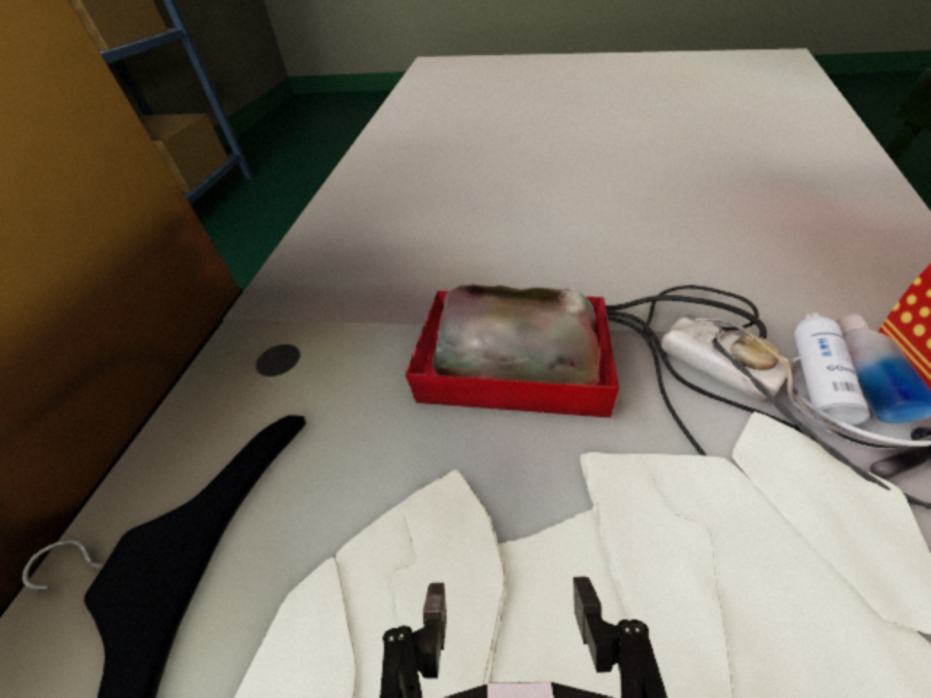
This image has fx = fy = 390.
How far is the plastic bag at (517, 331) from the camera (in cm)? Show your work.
Real size ≈ 16.6 cm
Edge pixels: (439, 327), (597, 337)
Apparent size = √((597 - 439)² + (337 - 327)²) = 158 px
Depth = focal length · real size / apparent size = 390 · 16.6 / 158 = 41.0 cm
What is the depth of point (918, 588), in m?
0.286
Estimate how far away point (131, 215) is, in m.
0.440
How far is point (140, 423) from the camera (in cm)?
45.7
